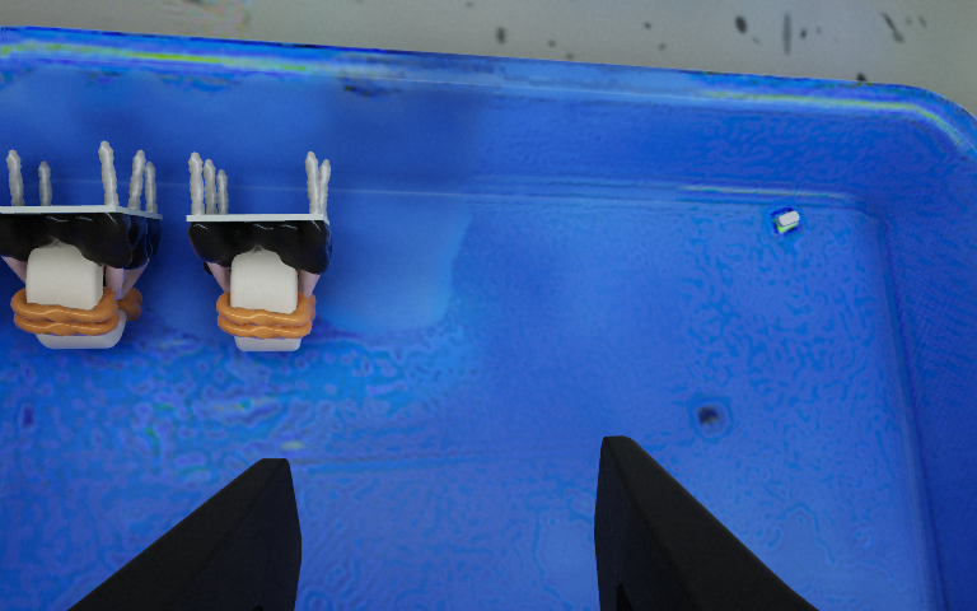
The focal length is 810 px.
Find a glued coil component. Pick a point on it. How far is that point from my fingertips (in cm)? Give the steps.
Where the fingertips would meet: at (445, 490), depth: about 8.9 cm
Glued coil component: at (247, 259), depth: about 16.1 cm
Forward = object depth - fingertip depth = 16.1 - 8.9 = 7.2 cm
Right of the fingertips: about -4.3 cm
Down from the fingertips: about -3.0 cm
Straight-line distance = sqrt(forward^2 + right^2 + down^2) = sqrt(7.2^2 + (-4.3)^2 + (-3.0)^2) = 8.9 cm
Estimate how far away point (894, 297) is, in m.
0.208
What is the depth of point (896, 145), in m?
0.199
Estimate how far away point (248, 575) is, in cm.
7.1
